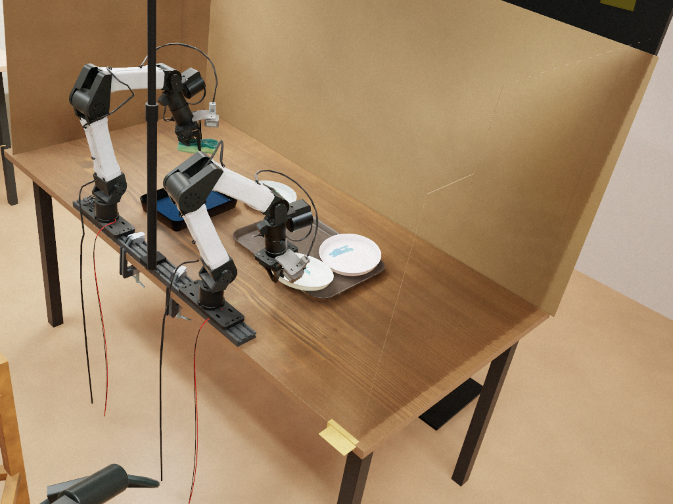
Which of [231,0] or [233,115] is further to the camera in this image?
[233,115]

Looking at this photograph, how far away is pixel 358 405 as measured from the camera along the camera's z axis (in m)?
1.679

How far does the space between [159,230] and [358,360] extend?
763 millimetres

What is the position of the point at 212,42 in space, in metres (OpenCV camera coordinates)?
(-0.474, -0.804, 2.770)

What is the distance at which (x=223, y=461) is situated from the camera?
2440 mm

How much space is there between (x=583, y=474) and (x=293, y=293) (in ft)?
4.471

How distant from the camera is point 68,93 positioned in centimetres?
245.6

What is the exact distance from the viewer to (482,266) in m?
2.196

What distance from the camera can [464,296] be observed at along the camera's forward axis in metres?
2.099

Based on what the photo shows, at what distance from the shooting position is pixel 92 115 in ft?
6.179

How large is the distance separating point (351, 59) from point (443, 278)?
76.3 cm

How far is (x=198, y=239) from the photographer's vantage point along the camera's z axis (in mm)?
1710

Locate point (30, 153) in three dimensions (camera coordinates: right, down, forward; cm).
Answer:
(-103.1, -33.1, 244.0)

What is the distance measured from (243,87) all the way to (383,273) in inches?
40.37

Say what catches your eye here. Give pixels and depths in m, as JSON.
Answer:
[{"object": "pale pink stained plate", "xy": [341, 256], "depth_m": 2.156}]

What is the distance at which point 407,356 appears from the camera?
6.054 ft

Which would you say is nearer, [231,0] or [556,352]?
[231,0]

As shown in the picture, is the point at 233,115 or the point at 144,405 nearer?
the point at 144,405
